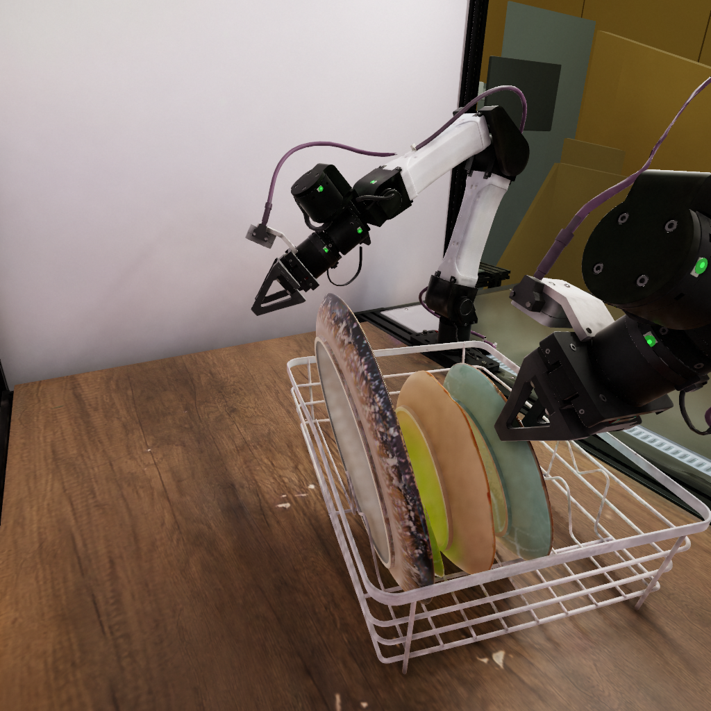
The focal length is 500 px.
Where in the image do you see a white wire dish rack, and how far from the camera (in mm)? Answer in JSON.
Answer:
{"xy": [583, 550], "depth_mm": 375}

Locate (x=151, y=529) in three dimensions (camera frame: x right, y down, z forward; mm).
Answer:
(-225, 192, 547)

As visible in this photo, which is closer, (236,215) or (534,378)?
(534,378)

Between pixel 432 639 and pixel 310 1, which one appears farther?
pixel 310 1

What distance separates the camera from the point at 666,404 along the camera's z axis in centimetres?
35.5

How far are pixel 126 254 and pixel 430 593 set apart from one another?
822mm

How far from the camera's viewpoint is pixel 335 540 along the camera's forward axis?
1.763 feet

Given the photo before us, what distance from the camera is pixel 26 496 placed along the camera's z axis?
59.2 centimetres

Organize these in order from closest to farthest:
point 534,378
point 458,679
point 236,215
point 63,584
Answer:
1. point 534,378
2. point 458,679
3. point 63,584
4. point 236,215

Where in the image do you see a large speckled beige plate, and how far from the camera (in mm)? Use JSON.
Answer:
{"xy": [347, 405], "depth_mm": 378}

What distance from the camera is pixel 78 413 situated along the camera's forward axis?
764 mm

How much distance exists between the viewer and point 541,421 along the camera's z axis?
41.7 cm

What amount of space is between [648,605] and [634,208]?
15.96 inches

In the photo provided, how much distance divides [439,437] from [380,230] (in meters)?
0.850

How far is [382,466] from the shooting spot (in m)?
0.327

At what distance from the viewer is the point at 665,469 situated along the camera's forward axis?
2.178ft

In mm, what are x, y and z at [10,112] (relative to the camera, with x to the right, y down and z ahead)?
(-530, -374, 762)

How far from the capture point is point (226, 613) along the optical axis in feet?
1.487

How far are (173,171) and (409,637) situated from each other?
85.2 cm
